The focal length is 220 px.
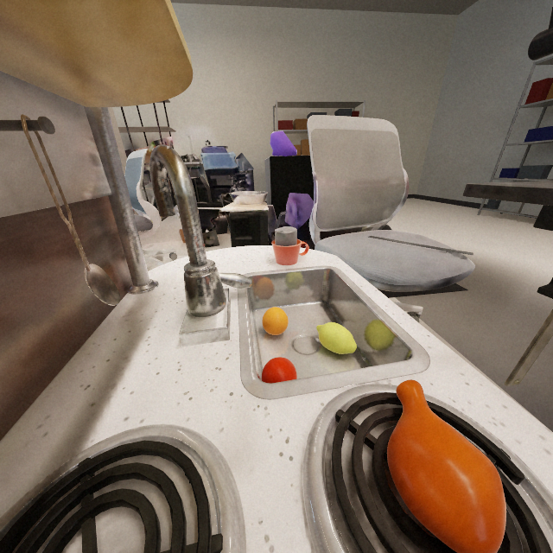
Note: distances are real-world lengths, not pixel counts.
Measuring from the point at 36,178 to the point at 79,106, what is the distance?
0.411 ft

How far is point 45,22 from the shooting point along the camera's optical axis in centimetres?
10.9

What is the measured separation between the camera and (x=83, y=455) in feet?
0.45

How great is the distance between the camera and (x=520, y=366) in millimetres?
240

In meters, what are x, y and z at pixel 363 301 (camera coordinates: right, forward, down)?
(0.121, 0.307, 0.034)

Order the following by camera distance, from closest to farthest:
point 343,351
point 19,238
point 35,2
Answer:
point 35,2, point 19,238, point 343,351

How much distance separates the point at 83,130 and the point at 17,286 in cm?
18.1

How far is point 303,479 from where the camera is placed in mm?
129

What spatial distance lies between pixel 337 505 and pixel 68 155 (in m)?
0.35

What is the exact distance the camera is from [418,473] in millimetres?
103

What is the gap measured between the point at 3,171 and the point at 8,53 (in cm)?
7.1

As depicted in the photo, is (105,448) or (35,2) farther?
(105,448)

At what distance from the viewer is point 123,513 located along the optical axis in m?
0.12

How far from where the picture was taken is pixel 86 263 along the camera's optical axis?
18.3cm

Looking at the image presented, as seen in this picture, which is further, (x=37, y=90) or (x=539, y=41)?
(x=539, y=41)

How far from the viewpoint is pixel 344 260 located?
2.381ft

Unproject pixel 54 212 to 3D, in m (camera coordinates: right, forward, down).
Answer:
(-0.229, 0.228, -0.066)
